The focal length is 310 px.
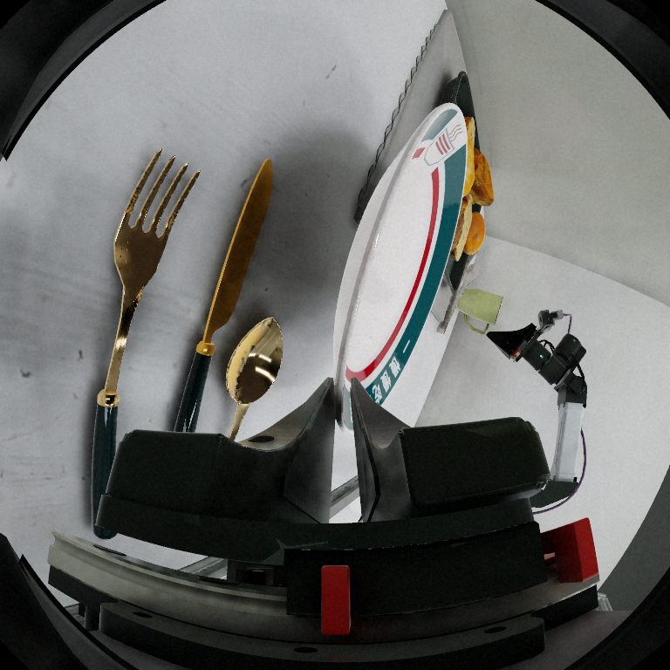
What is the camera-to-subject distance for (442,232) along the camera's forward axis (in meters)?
0.237

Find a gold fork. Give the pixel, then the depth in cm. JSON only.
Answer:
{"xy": [137, 250], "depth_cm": 10.7}

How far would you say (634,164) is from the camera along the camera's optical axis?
319 mm

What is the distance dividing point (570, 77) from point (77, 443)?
667mm

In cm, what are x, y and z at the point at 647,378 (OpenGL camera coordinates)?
(98.7, -13.6, -62.4)

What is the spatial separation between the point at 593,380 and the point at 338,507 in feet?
2.766

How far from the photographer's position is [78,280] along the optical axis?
0.091m

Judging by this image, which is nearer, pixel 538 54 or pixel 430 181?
pixel 430 181

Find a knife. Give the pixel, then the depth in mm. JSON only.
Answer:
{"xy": [253, 227], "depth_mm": 156}

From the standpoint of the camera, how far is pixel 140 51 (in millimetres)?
69

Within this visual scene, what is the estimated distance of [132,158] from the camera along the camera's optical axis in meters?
0.091

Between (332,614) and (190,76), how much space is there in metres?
0.168

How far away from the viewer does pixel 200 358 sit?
0.488 ft

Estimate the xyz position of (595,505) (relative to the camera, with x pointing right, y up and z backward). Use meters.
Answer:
(0.824, -0.540, -0.637)

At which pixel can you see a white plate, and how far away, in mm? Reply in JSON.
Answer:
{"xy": [418, 197], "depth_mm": 178}

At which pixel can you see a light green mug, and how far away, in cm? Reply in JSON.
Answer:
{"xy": [487, 301], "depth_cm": 75.0}

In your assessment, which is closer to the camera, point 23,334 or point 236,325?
point 23,334

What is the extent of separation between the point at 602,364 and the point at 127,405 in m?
1.095

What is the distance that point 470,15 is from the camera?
244 mm

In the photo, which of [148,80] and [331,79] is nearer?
[148,80]

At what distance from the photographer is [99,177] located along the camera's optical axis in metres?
0.084

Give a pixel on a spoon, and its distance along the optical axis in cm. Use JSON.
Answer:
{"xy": [243, 382], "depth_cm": 18.8}
